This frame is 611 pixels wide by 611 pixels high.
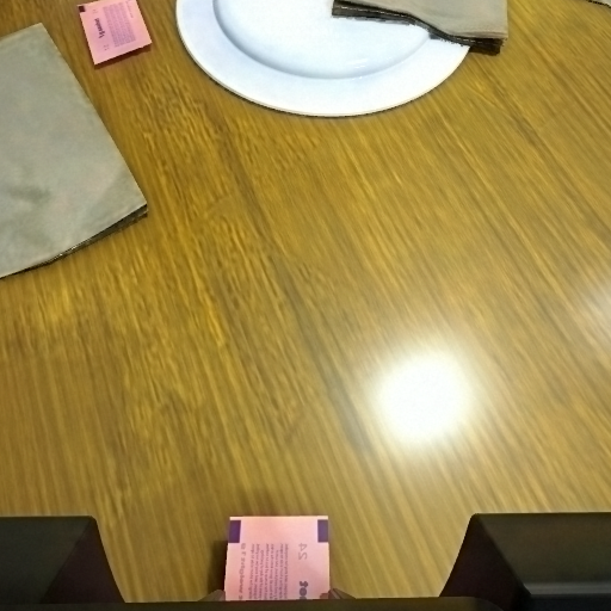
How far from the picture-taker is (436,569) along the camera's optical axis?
174 mm

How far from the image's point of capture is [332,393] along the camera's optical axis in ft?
0.663

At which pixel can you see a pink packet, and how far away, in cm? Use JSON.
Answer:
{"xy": [128, 31], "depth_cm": 28.8}

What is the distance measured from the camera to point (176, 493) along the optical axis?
183 millimetres

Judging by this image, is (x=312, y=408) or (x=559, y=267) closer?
(x=312, y=408)

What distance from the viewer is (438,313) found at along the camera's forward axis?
0.220 metres

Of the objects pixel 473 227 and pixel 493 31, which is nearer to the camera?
pixel 473 227

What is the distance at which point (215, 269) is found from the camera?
0.226 metres

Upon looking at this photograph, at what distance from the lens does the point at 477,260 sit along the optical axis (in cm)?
23.3

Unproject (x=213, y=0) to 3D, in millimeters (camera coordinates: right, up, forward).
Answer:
(-58, 189, 299)

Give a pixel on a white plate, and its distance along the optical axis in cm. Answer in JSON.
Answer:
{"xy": [236, 18], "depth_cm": 28.3}

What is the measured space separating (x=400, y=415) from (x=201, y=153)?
172 millimetres

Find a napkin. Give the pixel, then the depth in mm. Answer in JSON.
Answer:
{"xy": [13, 155], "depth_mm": 250}

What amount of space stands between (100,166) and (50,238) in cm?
4.9

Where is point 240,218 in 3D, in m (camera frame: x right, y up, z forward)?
(-0.033, 0.044, 0.239)

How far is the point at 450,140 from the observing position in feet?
0.867

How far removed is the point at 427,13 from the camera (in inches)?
11.32

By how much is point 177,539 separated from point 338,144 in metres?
0.210

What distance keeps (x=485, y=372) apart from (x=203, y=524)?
0.137 metres

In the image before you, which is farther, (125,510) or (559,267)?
(559,267)
